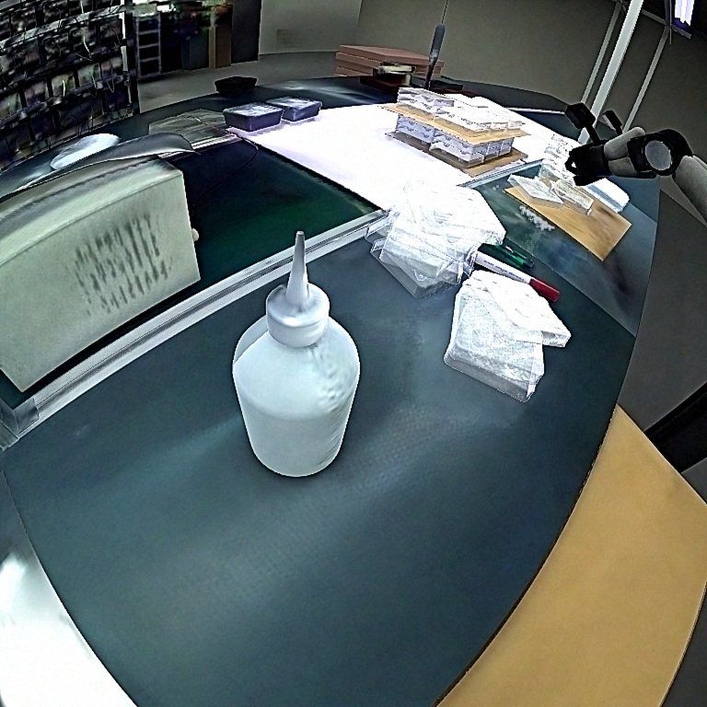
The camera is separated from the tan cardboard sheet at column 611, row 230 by 68.8cm.
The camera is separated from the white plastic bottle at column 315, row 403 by 19.3cm.
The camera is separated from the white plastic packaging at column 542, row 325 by 35.4cm.
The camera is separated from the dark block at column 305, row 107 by 73.4cm.
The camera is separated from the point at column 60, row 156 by 55.4cm.
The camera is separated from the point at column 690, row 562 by 25.0cm.
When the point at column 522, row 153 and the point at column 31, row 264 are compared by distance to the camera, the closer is the point at column 31, row 264.
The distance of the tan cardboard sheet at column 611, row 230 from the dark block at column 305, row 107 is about 79.2cm.
